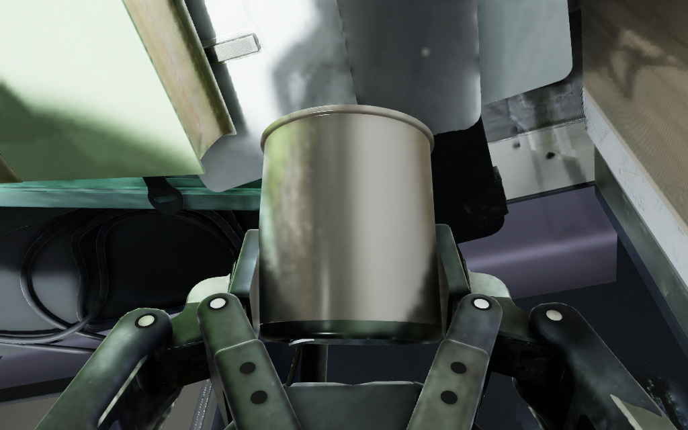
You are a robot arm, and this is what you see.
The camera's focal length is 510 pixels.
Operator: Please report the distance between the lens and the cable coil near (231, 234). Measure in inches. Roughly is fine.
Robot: roughly 15 in
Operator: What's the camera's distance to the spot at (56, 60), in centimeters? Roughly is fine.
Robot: roughly 20 cm
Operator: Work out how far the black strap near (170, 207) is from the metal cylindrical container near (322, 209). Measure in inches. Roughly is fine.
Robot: roughly 7 in
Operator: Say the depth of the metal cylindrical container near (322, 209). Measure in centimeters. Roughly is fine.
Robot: roughly 15 cm
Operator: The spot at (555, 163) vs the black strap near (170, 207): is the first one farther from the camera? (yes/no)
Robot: yes
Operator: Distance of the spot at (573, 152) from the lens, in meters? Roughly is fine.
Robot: roughly 1.42 m
